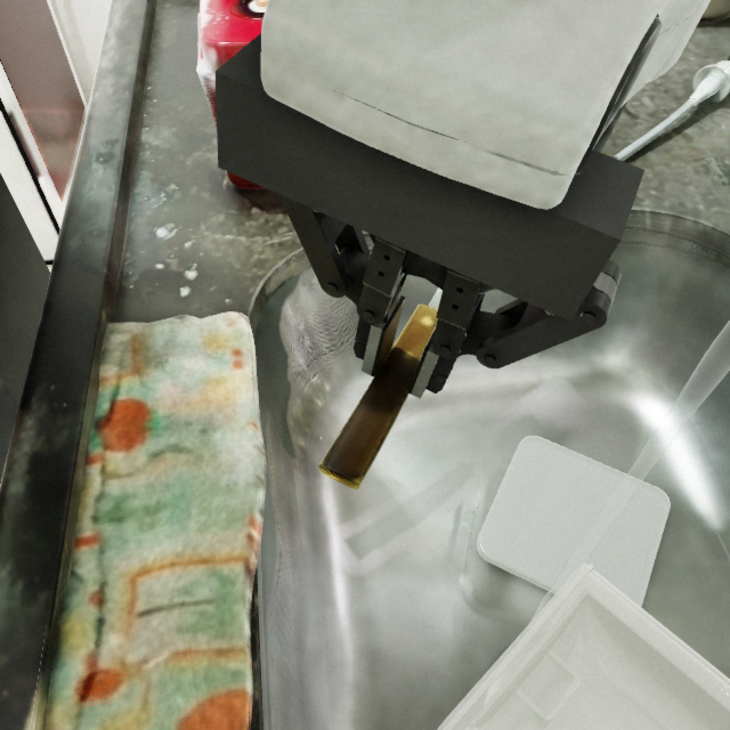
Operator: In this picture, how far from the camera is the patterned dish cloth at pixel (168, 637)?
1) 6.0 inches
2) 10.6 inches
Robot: 2
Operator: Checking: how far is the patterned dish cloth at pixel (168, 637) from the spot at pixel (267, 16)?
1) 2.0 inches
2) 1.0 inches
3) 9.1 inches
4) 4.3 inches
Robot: 3
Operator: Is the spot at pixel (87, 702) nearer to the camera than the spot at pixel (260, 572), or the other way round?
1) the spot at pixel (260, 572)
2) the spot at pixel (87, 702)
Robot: 2
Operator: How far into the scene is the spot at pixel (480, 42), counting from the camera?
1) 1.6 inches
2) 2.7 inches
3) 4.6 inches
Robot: 3
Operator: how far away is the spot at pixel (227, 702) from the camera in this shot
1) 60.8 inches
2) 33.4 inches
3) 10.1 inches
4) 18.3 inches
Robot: 3
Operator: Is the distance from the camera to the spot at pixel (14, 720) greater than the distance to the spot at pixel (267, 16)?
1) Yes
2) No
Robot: 1
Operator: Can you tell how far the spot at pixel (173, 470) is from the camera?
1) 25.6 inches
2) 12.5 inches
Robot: 2
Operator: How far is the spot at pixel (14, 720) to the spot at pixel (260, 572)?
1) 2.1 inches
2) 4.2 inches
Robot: 2
